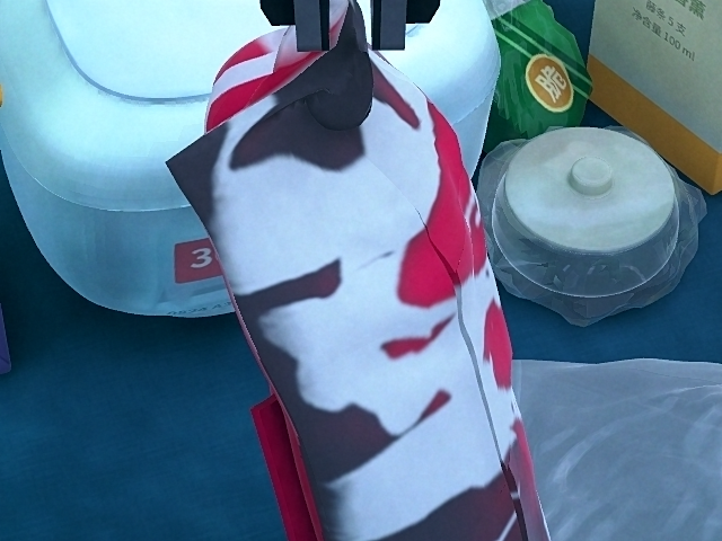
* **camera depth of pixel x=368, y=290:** 48 cm
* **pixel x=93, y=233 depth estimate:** 71 cm
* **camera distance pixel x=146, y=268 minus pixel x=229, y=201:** 27 cm
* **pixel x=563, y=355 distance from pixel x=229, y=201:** 33 cm
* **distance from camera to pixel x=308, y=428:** 49 cm
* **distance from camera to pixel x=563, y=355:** 77 cm
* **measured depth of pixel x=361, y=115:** 47 cm
